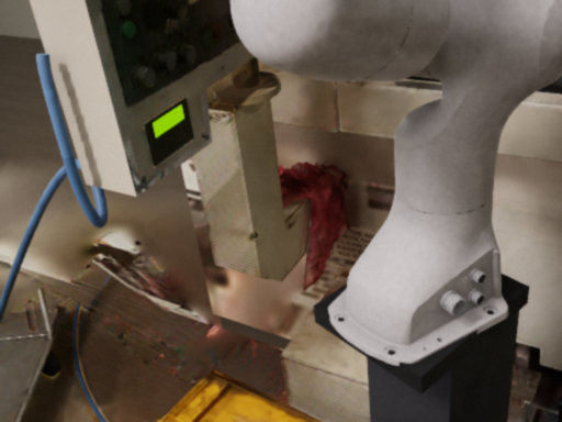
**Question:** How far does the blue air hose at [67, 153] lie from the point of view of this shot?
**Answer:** 68.9 centimetres.

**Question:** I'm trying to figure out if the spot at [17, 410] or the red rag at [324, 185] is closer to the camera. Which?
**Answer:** The red rag at [324, 185].

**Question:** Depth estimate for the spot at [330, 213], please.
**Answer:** 133.2 centimetres.

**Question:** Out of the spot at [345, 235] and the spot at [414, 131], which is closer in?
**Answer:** The spot at [414, 131].

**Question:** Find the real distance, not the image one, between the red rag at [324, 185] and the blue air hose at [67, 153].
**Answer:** 67.8 centimetres.

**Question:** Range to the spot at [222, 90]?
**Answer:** 101.6 centimetres.

